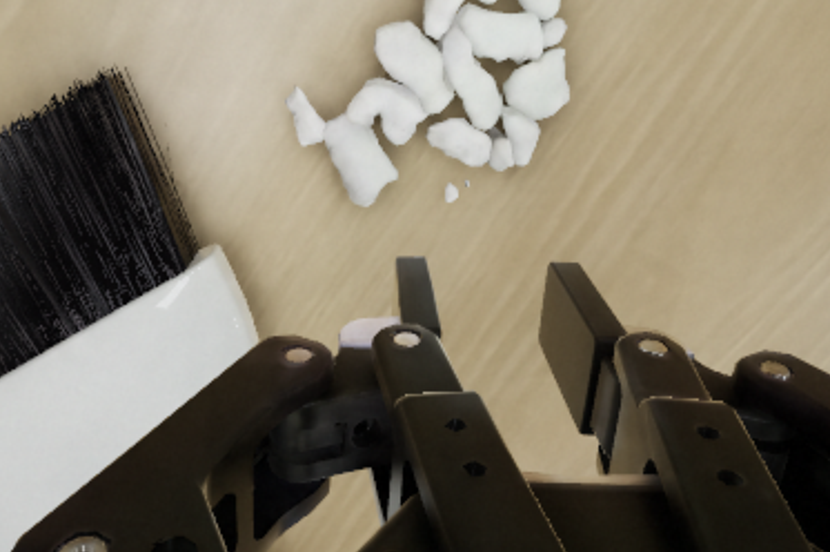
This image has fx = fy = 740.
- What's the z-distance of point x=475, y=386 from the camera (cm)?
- 27.5 centimetres.
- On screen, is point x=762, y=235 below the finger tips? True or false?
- False.
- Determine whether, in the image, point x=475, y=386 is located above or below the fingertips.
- Below.
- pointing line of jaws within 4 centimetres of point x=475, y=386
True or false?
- False.
